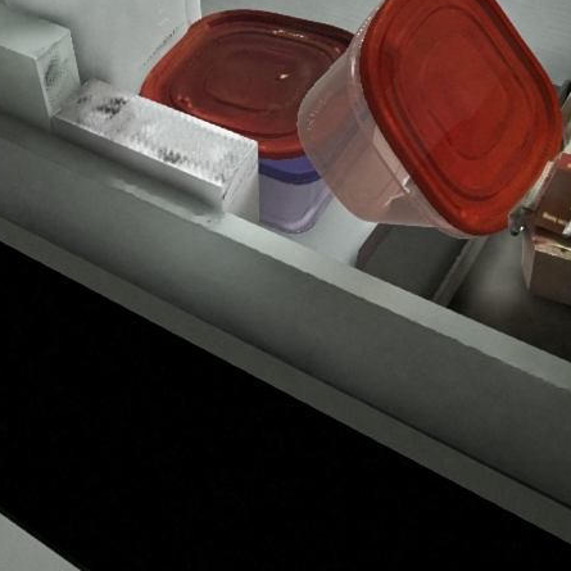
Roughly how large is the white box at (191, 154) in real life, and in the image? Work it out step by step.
Actual size ≈ 14.8 cm
Endpoints: (68, 101), (259, 184)
Apparent size = √((259 − 68)² + (184 − 101)²) = 208 px
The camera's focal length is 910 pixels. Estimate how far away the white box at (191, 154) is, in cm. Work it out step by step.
Distance = focal length × actual size / apparent size = 910 × 14.8 / 208 = 64.8 cm
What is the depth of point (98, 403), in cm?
93.3
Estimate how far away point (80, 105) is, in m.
0.64
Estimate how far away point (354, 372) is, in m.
0.58
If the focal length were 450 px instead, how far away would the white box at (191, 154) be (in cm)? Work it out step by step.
Distance = focal length × actual size / apparent size = 450 × 14.8 / 208 = 32.0 cm
